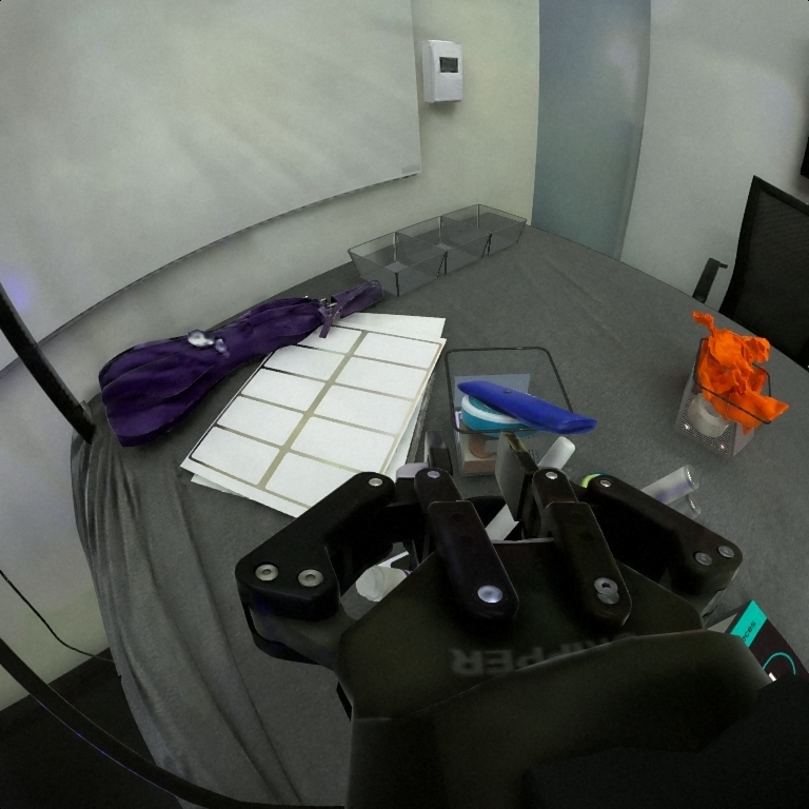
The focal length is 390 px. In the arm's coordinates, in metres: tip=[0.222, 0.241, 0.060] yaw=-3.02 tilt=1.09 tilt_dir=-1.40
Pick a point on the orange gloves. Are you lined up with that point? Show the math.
Orange gloves: pixel (741, 374)
Going straight down, the gripper lands at: (463, 502)
Offset right in the picture ≈ 0.323 m
Offset up in the picture ≈ 0.141 m
Picture right, in the arm's axes = (cos(yaw), sin(yaw)) = (cos(-3.02), sin(-3.02)) = (-0.993, -0.121)
Picture up, in the arm's axes = (-sin(yaw), cos(yaw)) = (0.121, -0.993)
Move = offset right × picture right + offset up × picture up = 0.323 × (-0.993, -0.121) + 0.141 × (0.121, -0.993) = (-0.304, -0.179) m
Goal = tip + move = (0.222, 0.241) + (-0.304, -0.179) = (-0.082, 0.062) m
Length of the move = √((-0.304)² + (-0.179)²) = 0.353 m
Lined up (within 0.02 m)? 0.353 ≥ 0.02, so no
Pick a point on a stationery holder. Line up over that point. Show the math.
Stationery holder: pixel (725, 435)
Going straight down, the gripper lands at: (463, 502)
Offset right in the picture ≈ 0.299 m
Offset up in the picture ≈ 0.097 m
Picture right, in the arm's axes = (cos(yaw), sin(yaw)) = (cos(-3.02), sin(-3.02)) = (-0.993, -0.121)
Picture up, in the arm's axes = (-sin(yaw), cos(yaw)) = (0.121, -0.993)
Move = offset right × picture right + offset up × picture up = 0.299 × (-0.993, -0.121) + 0.097 × (0.121, -0.993) = (-0.285, -0.133) m
Goal = tip + move = (0.222, 0.241) + (-0.285, -0.133) = (-0.063, 0.108) m
Length of the move = √((-0.285)² + (-0.133)²) = 0.315 m
Lined up before the move (within 0.02 m)? 0.315 ≥ 0.02, so no
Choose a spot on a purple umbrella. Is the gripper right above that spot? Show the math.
Purple umbrella: pixel (166, 392)
Going straight down, the gripper lands at: (463, 502)
Offset right in the picture ≈ -0.294 m
Offset up in the picture ≈ 0.157 m
Picture right, in the arm's axes = (cos(yaw), sin(yaw)) = (cos(-3.02), sin(-3.02)) = (-0.993, -0.121)
Picture up, in the arm's axes = (-sin(yaw), cos(yaw)) = (0.121, -0.993)
Move = offset right × picture right + offset up × picture up = -0.294 × (-0.993, -0.121) + 0.157 × (0.121, -0.993) = (0.311, -0.120) m
Goal = tip + move = (0.222, 0.241) + (0.311, -0.120) = (0.533, 0.121) m
Length of the move = √(0.311² + (-0.120)²) = 0.333 m
Lined up (within 0.02 m)? 0.333 ≥ 0.02, so no
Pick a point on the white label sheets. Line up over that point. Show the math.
White label sheets: pixel (361, 382)
Going straight down, the gripper lands at: (463, 502)
Offset right in the picture ≈ -0.090 m
Offset up in the picture ≈ 0.218 m
Picture right, in the arm's axes = (cos(yaw), sin(yaw)) = (cos(-3.02), sin(-3.02)) = (-0.993, -0.121)
Picture up, in the arm's axes = (-sin(yaw), cos(yaw)) = (0.121, -0.993)
Move = offset right × picture right + offset up × picture up = -0.090 × (-0.993, -0.121) + 0.218 × (0.121, -0.993) = (0.116, -0.206) m
Goal = tip + move = (0.222, 0.241) + (0.116, -0.206) = (0.338, 0.035) m
Length of the move = √(0.116² + (-0.206)²) = 0.236 m
Lined up before the move (within 0.02 m)? 0.236 ≥ 0.02, so no
